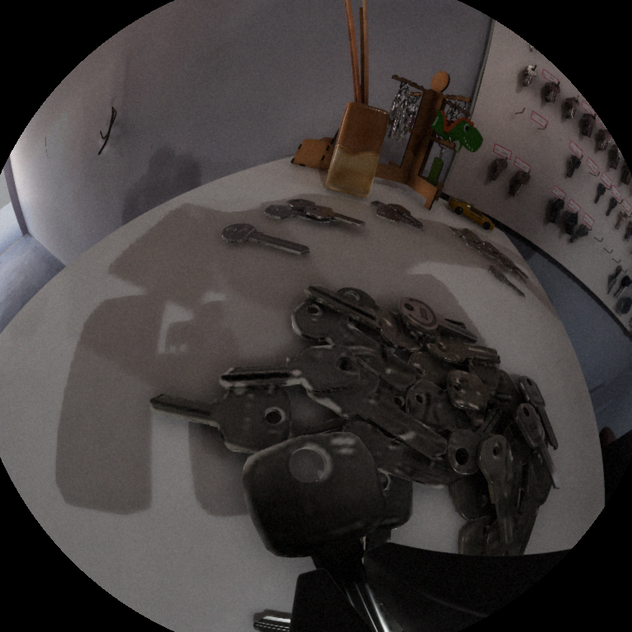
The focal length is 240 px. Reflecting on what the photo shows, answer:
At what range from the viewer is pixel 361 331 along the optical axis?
9.7 cm

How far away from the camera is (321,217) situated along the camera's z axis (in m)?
0.156

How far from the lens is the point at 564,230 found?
0.258 metres

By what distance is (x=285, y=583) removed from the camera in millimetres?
34

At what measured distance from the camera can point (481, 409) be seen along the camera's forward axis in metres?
0.071

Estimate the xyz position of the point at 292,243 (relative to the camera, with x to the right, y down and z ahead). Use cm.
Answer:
(-1.4, -4.2, 13.3)

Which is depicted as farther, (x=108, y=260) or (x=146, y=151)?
(x=146, y=151)

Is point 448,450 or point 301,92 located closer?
point 448,450

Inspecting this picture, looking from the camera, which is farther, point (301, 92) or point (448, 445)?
point (301, 92)

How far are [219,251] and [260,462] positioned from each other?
11.5cm

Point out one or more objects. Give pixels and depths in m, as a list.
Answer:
- key (348,508): 0.030 m
- reed diffuser bottle (360,166): 0.198 m

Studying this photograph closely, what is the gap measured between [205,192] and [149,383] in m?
0.183

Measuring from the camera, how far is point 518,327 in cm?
12.9

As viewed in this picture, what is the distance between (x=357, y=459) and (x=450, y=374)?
6.6cm

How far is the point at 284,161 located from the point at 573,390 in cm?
42.1

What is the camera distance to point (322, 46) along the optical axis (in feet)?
0.732

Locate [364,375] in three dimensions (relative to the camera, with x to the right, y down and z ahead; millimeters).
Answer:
(17, 21, 80)

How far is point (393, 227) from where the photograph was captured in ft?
0.611
